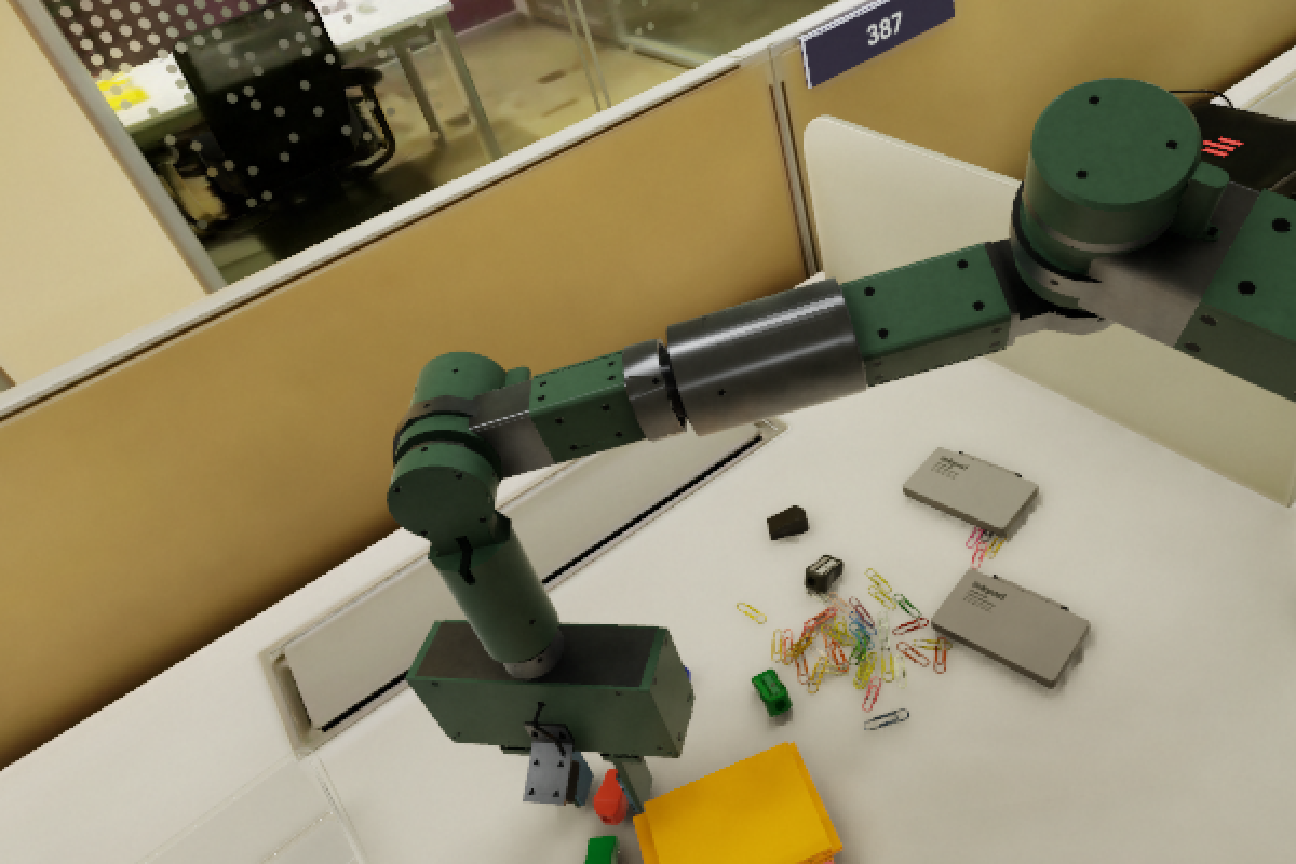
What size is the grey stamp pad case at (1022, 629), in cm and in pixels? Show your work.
True size ≈ 9.8 cm
Endpoints: (950, 593), (1075, 656)
Size in pixels = √((1075 − 950)² + (656 − 593)²) = 140 px
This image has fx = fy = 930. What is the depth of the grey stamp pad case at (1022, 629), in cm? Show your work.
Depth = focal length × true size / size in pixels = 930 × 9.8 / 140 = 65.1 cm
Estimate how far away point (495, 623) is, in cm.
48.9
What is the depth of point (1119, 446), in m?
0.79
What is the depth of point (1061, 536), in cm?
73.2
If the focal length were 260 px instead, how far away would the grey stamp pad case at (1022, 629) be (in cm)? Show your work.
Depth = focal length × true size / size in pixels = 260 × 9.8 / 140 = 18.2 cm
